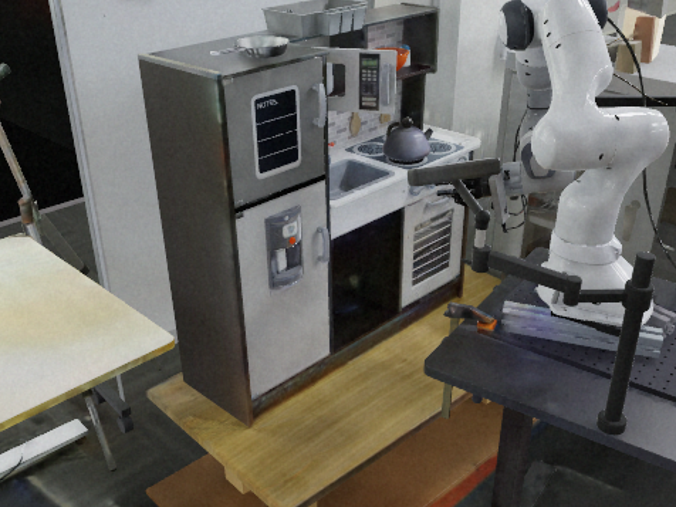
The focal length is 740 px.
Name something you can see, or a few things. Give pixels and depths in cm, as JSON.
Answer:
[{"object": "frying pan", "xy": [262, 43], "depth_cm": 168.0}, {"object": "kettle", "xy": [412, 146], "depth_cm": 202.3}, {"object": "fridge door", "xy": [286, 144], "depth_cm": 165.0}, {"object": "oven door", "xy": [432, 222], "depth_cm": 218.1}]

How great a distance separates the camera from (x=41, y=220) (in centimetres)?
216.0

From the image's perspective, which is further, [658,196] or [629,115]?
[658,196]

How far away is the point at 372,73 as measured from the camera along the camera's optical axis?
1.735 meters

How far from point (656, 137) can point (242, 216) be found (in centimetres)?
84.1

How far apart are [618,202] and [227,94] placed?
783 millimetres

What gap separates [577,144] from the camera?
4.318 feet

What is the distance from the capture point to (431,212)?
85.03 inches

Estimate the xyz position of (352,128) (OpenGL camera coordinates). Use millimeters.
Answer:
(43, 366, -2188)

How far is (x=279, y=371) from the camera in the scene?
1.879m

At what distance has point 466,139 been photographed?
87.47 inches

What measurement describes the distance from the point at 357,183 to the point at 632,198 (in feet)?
2.699

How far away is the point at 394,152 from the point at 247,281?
597 millimetres

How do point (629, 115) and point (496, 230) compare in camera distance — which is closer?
point (629, 115)

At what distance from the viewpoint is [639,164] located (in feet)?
4.461

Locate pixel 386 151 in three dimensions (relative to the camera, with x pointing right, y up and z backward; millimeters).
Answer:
(134, 281, -2052)

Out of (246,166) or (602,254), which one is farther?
(246,166)

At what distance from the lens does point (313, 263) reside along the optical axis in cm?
184.2
